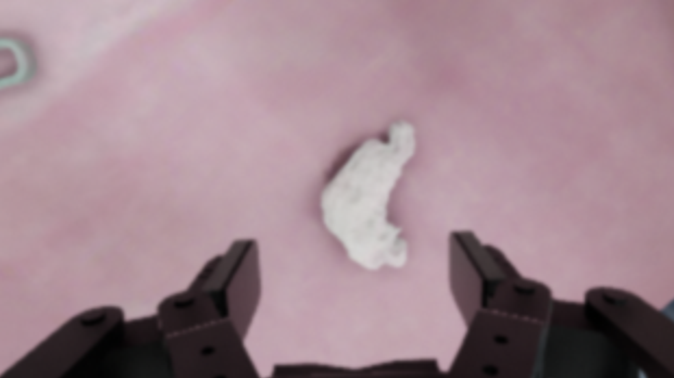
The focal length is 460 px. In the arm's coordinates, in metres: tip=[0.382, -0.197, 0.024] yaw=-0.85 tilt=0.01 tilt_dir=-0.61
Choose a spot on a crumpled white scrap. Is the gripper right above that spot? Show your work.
Crumpled white scrap: pixel (377, 174)
Where the gripper would land: (351, 208)
Offset right in the image ≈ 0.012 m
Offset up in the image ≈ 0.015 m
Image right, in the arm's axes = (cos(yaw), sin(yaw)) = (cos(-0.85), sin(-0.85)) = (0.660, -0.751)
Image up, in the arm's axes = (-sin(yaw), cos(yaw)) = (0.751, 0.660)
Move = offset right × image right + offset up × image up = 0.012 × (0.660, -0.751) + 0.015 × (0.751, 0.660) = (0.019, 0.001) m
Goal = tip + move = (0.382, -0.197) + (0.019, 0.001) = (0.401, -0.196) m
Distance to move = √(0.019² + 0.001²) = 0.019 m
Lined up (within 0.02 m)? 0.019 < 0.02, so yes
